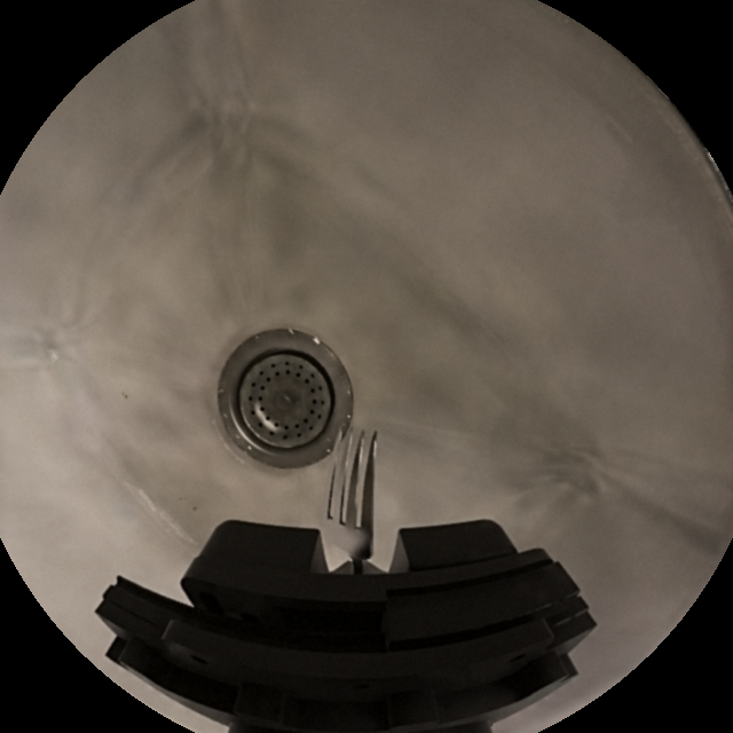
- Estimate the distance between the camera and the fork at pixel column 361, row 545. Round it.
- I'd estimate 4 in.
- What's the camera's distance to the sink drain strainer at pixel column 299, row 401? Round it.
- The depth is 10 in.
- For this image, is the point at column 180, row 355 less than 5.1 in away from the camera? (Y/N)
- N
